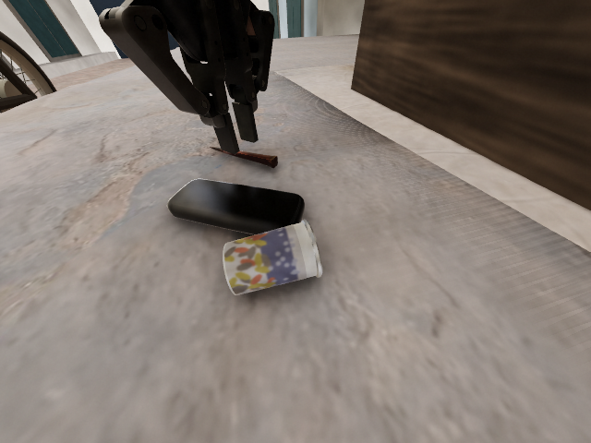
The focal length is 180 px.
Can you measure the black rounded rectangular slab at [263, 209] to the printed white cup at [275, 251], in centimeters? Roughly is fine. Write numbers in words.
Five centimetres.

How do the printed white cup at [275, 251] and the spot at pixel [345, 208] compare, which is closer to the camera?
The printed white cup at [275, 251].

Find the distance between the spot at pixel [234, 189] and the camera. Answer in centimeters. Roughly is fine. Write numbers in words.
Sixteen centimetres.

